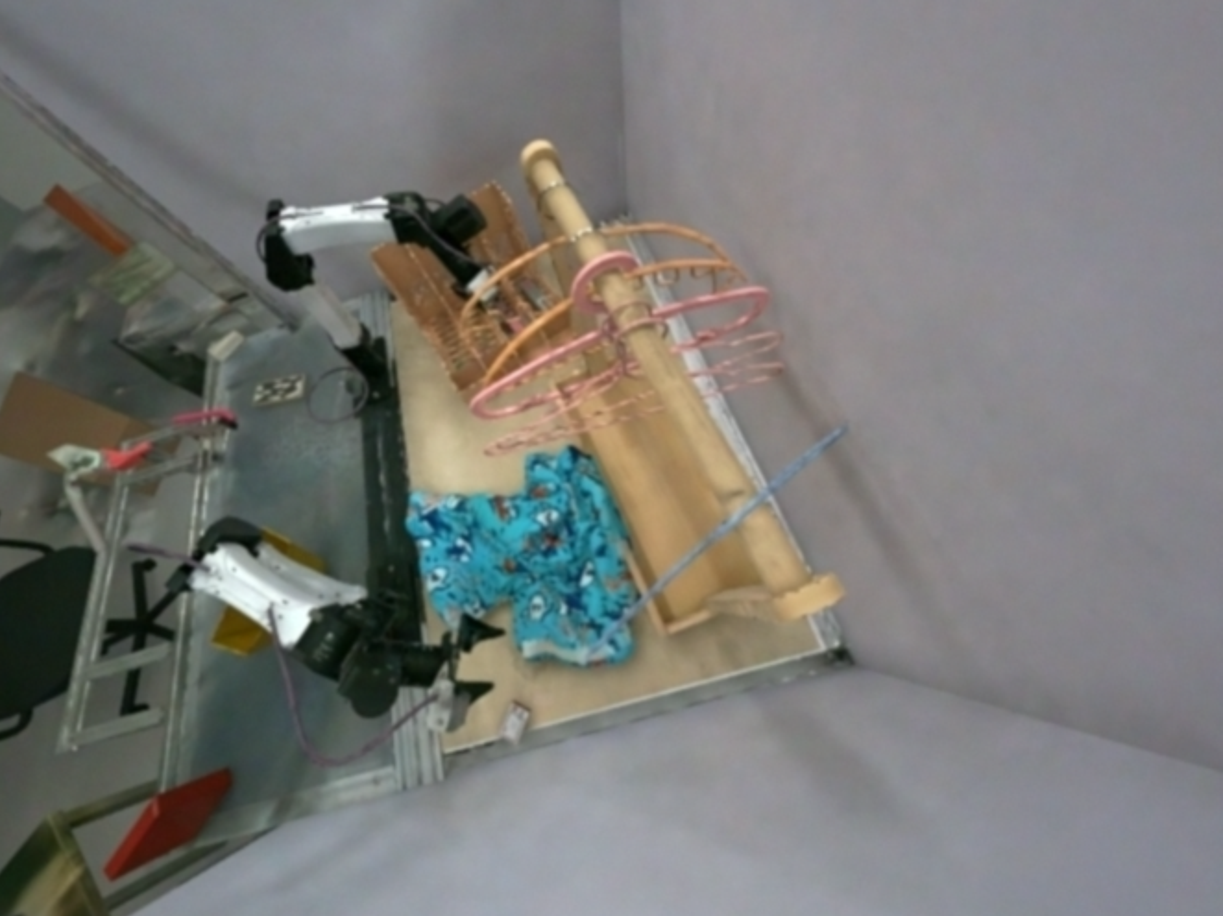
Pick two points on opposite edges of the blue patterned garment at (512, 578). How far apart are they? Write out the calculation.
Physical size ≈ 40.4 cm
Edge pixels: (433, 605), (629, 540)
Size in pixels = √((629 - 433)² + (605 - 540)²) = 206 px
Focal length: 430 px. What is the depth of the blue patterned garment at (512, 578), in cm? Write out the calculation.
Distance = focal length × physical size / size in pixels = 430 × 40.4 / 206 = 84.3 cm
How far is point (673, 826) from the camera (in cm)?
39.1
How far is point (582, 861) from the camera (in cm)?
37.6
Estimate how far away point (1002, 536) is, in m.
0.373
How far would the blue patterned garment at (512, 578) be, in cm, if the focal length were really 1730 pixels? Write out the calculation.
Distance = focal length × physical size / size in pixels = 1730 × 40.4 / 206 = 339.3 cm
